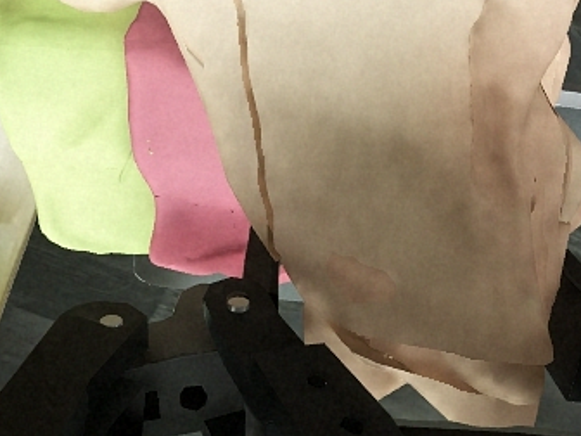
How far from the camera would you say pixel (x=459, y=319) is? 0.118m
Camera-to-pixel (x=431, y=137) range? 0.114m
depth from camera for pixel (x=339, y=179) 0.115m
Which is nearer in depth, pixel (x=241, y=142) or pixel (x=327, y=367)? Pixel (x=327, y=367)
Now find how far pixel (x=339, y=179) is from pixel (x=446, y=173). 0.017m
